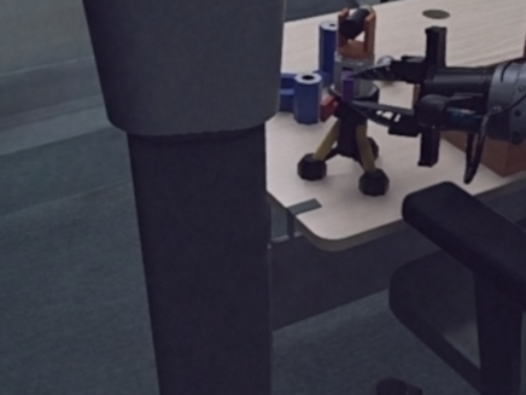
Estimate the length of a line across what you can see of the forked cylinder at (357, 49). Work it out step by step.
True span ≈ 4.3 cm
Edge pixels: (336, 49), (374, 50)
Span in pixels = √((374 - 336)² + (50 - 49)²) = 38 px
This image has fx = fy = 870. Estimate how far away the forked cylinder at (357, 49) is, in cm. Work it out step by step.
Distance from the camera = focal length · true span / span in pixels = 870 · 4.3 / 38 = 98.4 cm
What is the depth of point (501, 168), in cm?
107.4
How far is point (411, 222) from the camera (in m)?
0.896
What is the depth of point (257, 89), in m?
0.725
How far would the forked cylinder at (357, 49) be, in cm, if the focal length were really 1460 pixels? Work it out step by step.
Distance from the camera = focal length · true span / span in pixels = 1460 · 4.3 / 38 = 165.2 cm
